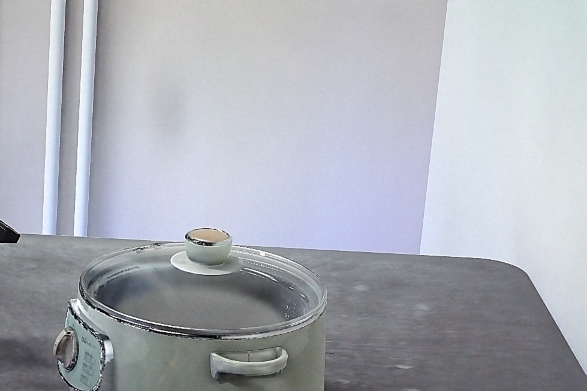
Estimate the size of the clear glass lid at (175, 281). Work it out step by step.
True size: about 23.5 cm
Edge pixels: (79, 281), (322, 281)
Size in the image = 322 - 79 = 243 px
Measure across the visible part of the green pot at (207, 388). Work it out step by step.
True size: about 25.3 cm
Edge pixels: (57, 361), (324, 384)
Size in the image = sqrt((324 - 57)^2 + (384 - 361)^2) = 268 px
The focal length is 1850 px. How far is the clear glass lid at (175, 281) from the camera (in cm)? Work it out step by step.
Depth = focal length * true size / size in the image = 1850 * 23.5 / 243 = 178.9 cm
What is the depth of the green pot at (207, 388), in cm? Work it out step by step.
Depth = focal length * true size / size in the image = 1850 * 25.3 / 268 = 174.6 cm
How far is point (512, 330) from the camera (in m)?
2.10
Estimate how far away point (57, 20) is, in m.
2.87
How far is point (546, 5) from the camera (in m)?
2.25
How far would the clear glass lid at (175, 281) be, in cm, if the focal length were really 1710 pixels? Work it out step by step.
Depth = focal length * true size / size in the image = 1710 * 23.5 / 243 = 165.4 cm
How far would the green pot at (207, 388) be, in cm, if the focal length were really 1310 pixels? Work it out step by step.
Depth = focal length * true size / size in the image = 1310 * 25.3 / 268 = 123.7 cm
